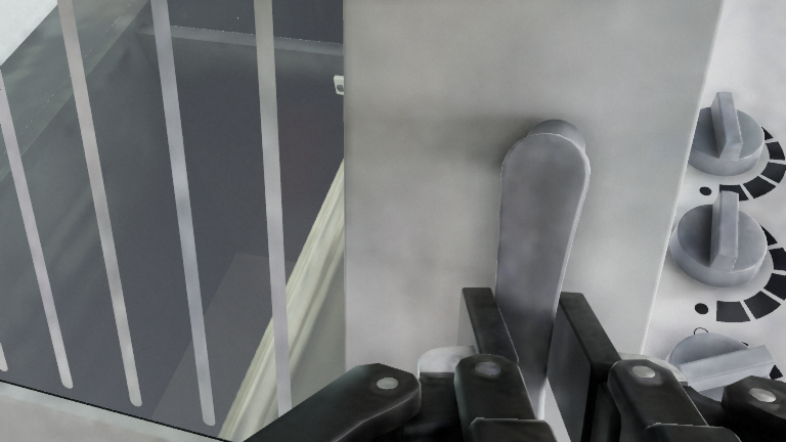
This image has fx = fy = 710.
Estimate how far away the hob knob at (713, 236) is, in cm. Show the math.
Actual size: about 4.1 cm
Endpoints: (693, 207), (744, 283)
Size in pixels = sqrt((744 - 693)^2 + (283 - 207)^2) = 92 px
Depth = focal length * actual size / size in pixels = 710 * 4.1 / 92 = 31.6 cm
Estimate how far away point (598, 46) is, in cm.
15.7
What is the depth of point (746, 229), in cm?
32.9
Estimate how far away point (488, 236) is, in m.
0.19
